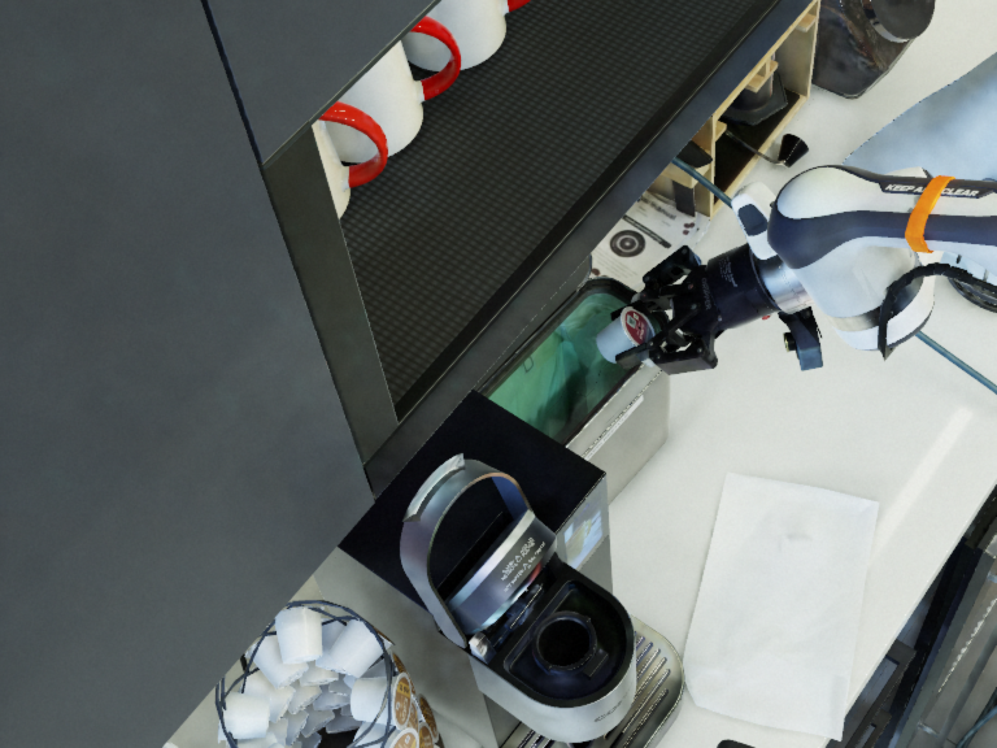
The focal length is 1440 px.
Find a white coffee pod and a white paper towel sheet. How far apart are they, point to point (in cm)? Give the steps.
White coffee pod: at (625, 333), depth ≈ 145.1 cm
White paper towel sheet: at (797, 623), depth ≈ 155.0 cm
Difference in the image plane ≈ 36.7 cm
Depth difference = 155.0 - 145.1 = 9.9 cm
Straight-line distance = √(difference in the image plane² + depth difference²) = √(36.7² + 9.9²) = 38.0 cm
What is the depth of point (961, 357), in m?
1.71
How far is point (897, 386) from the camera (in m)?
1.70
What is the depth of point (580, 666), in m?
1.24
